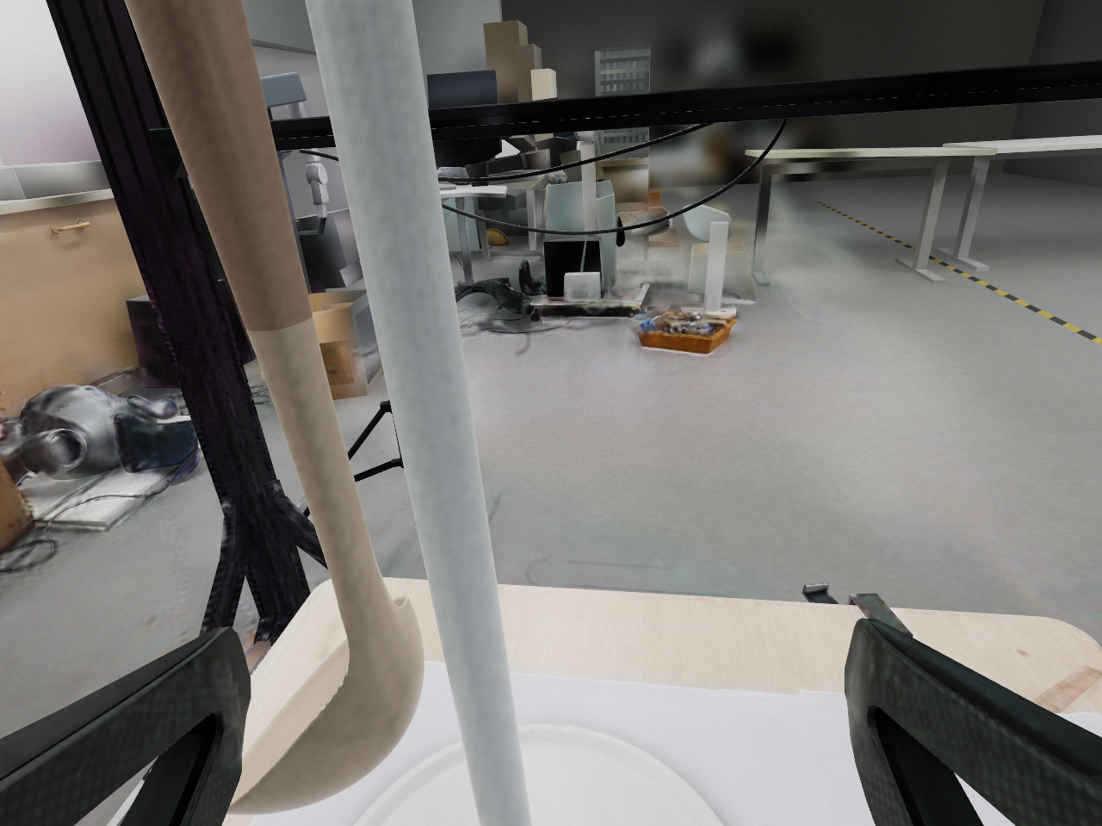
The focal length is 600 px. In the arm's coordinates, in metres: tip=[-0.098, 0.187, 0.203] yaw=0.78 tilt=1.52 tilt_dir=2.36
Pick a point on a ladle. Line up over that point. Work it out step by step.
Ladle: pixel (300, 748)
Spot straight below the gripper: below the picture
Gap right in the picture ≈ -0.076 m
Gap up in the picture ≈ 0.048 m
Picture right, in the arm's axes = (cos(yaw), sin(yaw)) = (cos(0.78), sin(0.78)) = (0.711, 0.703)
Picture up, in the arm's axes = (-sin(yaw), cos(yaw)) = (-0.703, 0.711)
Move = gap right · picture right + gap up · picture up = -0.076 · (0.711, 0.703) + 0.048 · (-0.703, 0.711) = (-0.088, -0.019) m
Goal = tip + move = (-0.098, 0.187) + (-0.088, -0.019) = (-0.186, 0.168) m
Distance to move = √((-0.088)² + (-0.019)²) = 0.090 m
Lined up before the move (within 0.02 m)? 0.090 ≥ 0.02, so no
